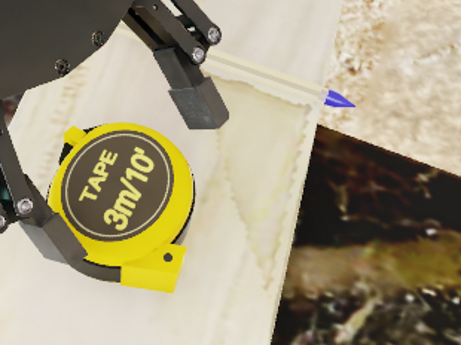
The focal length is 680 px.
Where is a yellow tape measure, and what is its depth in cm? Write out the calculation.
Position in the image: (128, 168)
Opposite edges: (106, 280), (133, 123)
Apparent span = √((133 - 106)² + (280 - 123)²) = 159 px
Real span ≈ 6.4 cm
Depth = focal length × real span / apparent span = 680 × 6.4 / 159 = 27.4 cm
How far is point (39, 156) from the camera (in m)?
0.286
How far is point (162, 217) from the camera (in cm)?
25.2
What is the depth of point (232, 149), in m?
0.296
